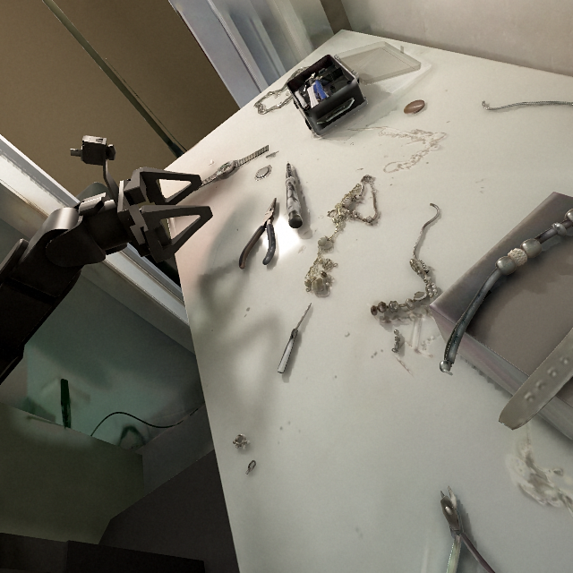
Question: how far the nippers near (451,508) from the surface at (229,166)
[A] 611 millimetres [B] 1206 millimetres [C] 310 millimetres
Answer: [A] 611 millimetres

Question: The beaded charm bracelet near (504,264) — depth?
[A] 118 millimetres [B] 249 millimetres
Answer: [B] 249 millimetres

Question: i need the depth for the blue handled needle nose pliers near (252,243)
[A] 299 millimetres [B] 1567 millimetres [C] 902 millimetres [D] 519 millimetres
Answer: [D] 519 millimetres

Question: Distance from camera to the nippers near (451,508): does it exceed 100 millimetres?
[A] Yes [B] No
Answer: [A] Yes

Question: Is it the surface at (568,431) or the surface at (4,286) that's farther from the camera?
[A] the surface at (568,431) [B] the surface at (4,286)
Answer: [B] the surface at (4,286)

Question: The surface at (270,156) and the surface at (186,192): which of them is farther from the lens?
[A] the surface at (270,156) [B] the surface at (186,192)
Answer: [A] the surface at (270,156)

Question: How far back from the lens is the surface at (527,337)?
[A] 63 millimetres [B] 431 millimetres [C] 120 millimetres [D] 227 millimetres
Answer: [D] 227 millimetres

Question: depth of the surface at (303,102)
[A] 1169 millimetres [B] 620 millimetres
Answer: [B] 620 millimetres

